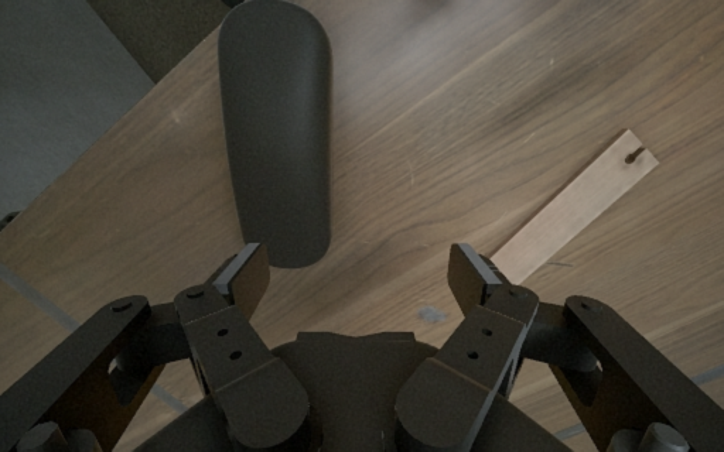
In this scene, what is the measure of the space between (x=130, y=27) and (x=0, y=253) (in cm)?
104.9

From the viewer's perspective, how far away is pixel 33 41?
65.6cm

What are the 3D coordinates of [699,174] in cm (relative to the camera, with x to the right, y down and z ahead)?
(24.3, -3.7, 20.8)

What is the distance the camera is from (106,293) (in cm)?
25.0

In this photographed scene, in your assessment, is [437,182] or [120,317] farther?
[437,182]

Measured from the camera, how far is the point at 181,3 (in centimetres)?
90.0

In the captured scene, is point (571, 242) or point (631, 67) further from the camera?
point (571, 242)

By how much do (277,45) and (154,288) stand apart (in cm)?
22.2

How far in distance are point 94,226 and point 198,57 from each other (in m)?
0.158

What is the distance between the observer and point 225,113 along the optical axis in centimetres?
16.1

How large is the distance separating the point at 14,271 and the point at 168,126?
19.6cm

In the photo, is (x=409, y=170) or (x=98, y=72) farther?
(x=98, y=72)

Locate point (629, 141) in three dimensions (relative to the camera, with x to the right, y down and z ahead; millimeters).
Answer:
(180, -57, 195)

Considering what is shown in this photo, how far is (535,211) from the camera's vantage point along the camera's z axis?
0.218 metres

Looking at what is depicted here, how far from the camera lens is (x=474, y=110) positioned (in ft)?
0.639

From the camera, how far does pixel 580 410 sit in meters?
0.078

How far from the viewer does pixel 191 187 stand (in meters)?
0.216

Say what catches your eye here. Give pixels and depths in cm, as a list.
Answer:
- glasses case (265, 89): 15.4 cm
